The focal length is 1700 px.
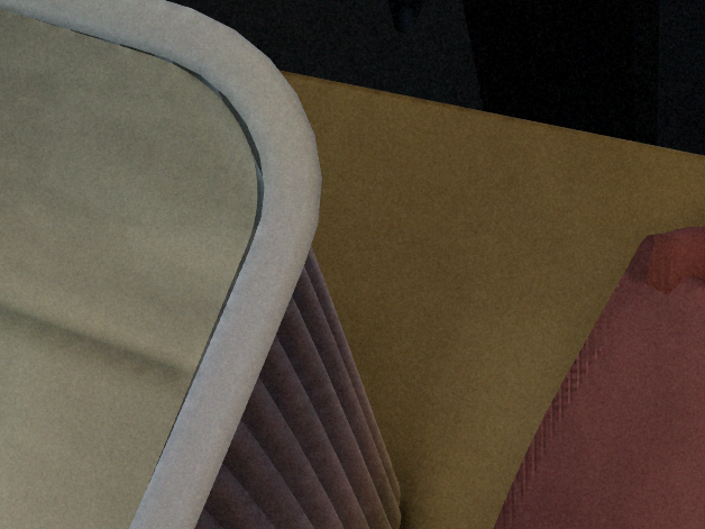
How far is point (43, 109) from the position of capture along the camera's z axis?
0.24 meters

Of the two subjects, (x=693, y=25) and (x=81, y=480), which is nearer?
(x=81, y=480)

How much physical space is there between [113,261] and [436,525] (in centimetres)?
9.1

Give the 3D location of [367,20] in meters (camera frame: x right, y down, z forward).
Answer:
(0.012, -0.187, 1.304)

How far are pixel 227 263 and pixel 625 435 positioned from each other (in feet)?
0.24

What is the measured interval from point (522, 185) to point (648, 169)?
1.07 inches

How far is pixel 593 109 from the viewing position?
82.4 centimetres

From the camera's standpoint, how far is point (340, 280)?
36.5 cm

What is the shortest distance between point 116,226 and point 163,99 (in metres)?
0.06

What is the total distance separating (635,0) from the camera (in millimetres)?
727

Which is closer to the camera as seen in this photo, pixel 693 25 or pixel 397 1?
pixel 397 1

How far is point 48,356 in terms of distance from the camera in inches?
14.18

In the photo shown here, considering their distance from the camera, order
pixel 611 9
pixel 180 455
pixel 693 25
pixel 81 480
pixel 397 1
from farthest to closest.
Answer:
pixel 693 25 → pixel 611 9 → pixel 397 1 → pixel 81 480 → pixel 180 455

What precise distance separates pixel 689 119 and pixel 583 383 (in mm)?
965

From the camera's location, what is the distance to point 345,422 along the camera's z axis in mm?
256

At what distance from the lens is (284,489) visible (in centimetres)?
23.3

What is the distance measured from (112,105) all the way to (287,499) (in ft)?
0.19

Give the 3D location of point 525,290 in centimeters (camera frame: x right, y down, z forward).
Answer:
(3.6, 0.5, 35.7)

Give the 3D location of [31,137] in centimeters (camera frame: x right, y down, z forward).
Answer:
(-4.7, -1.9, 25.3)

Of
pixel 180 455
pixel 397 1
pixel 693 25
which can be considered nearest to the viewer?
pixel 180 455

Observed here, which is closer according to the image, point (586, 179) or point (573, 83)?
point (586, 179)

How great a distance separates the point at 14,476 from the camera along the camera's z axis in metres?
0.35

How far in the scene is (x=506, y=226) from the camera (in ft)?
1.19
